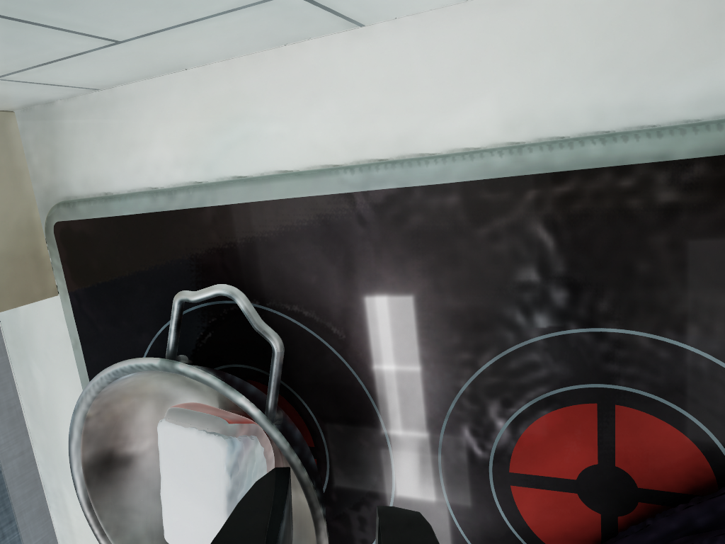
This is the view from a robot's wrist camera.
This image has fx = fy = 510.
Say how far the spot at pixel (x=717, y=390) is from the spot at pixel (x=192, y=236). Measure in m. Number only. 0.154
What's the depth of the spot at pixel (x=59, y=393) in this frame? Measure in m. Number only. 0.223
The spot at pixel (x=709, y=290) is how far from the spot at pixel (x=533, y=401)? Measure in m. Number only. 0.050
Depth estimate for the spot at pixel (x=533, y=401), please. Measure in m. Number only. 0.138
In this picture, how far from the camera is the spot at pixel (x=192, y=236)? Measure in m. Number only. 0.170
